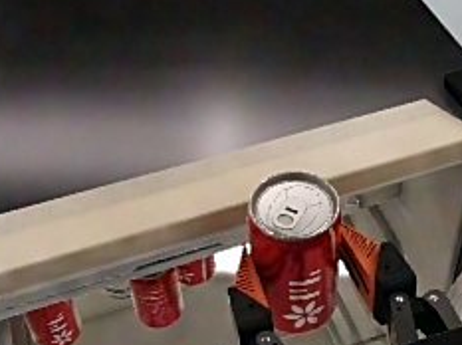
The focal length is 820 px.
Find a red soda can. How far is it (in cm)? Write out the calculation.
Position in the image: (292, 240)
Endpoints: (250, 251), (338, 251)
Span in pixels = 338 - 250 = 88 px
Real span ≈ 5.2 cm
Depth = focal length · real span / span in pixels = 820 · 5.2 / 88 = 48.5 cm
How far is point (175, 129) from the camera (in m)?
0.600
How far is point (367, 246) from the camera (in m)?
0.491
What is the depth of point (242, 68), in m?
0.645
